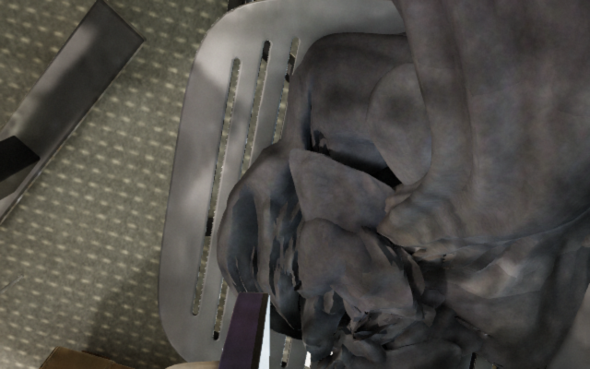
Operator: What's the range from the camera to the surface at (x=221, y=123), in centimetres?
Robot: 66.7 cm.
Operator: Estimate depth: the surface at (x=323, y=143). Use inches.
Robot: 24.7 in.
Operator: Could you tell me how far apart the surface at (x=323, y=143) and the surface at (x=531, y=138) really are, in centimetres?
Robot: 29.1 cm.
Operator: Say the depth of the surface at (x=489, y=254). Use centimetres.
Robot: 58.8 cm.
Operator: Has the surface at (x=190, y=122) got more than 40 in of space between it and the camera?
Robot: No.
